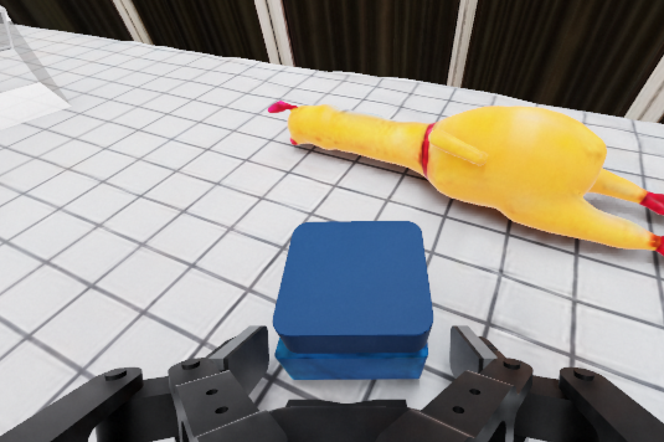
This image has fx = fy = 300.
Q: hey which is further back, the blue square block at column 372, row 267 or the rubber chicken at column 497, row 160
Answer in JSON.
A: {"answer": "rubber chicken"}
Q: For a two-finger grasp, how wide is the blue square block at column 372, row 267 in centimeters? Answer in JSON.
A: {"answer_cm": 6.4}
